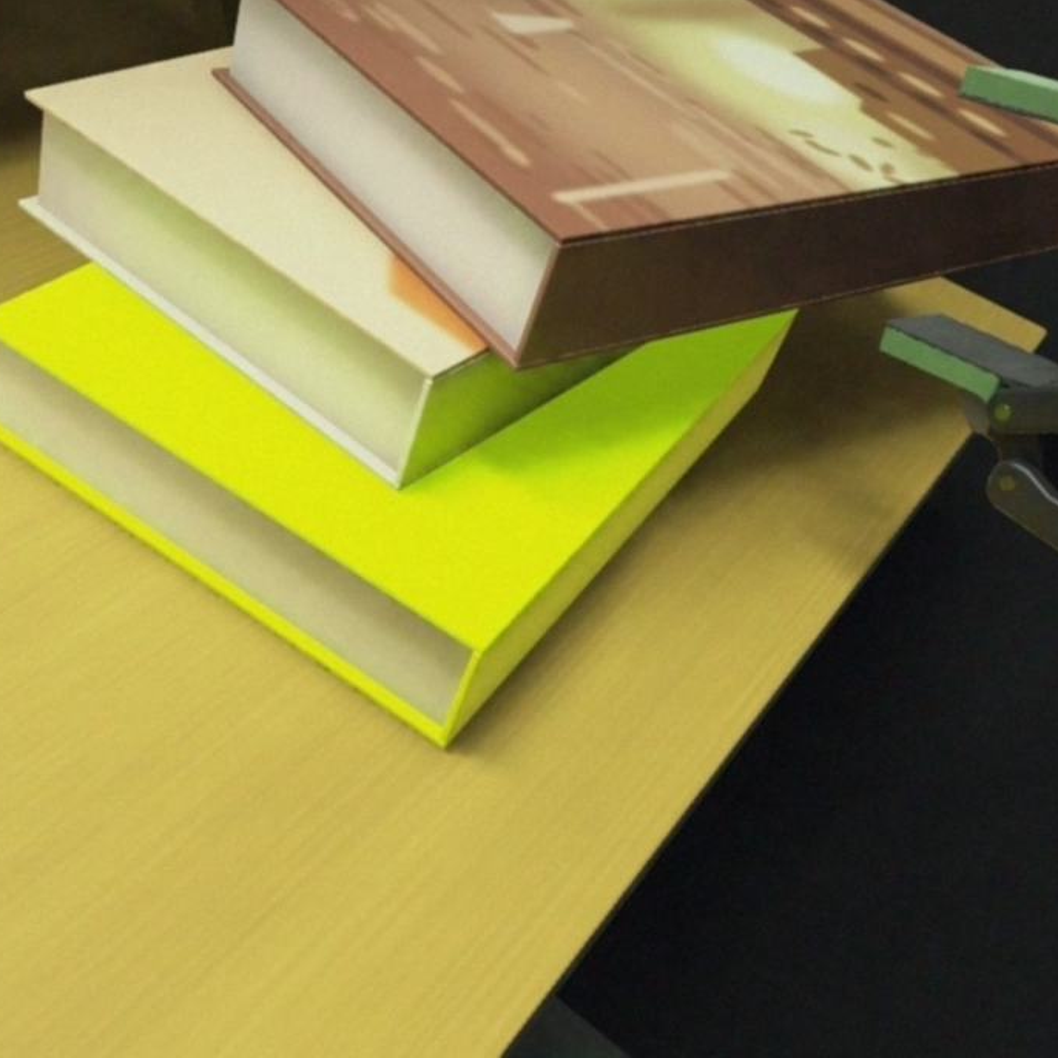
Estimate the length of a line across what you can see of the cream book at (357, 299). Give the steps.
True span ≈ 17.6 cm
Edges: (55, 84), (522, 417)
Span in pixels = sqrt((522 - 55)^2 + (417 - 84)^2) = 574 px
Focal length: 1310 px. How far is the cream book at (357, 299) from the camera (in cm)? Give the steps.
Distance from the camera = focal length * true span / span in pixels = 1310 * 17.6 / 574 = 40.2 cm
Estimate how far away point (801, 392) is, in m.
0.517
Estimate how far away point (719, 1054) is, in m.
1.018
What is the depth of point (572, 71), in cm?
39.4
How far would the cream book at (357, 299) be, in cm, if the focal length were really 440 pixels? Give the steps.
Distance from the camera = focal length * true span / span in pixels = 440 * 17.6 / 574 = 13.5 cm
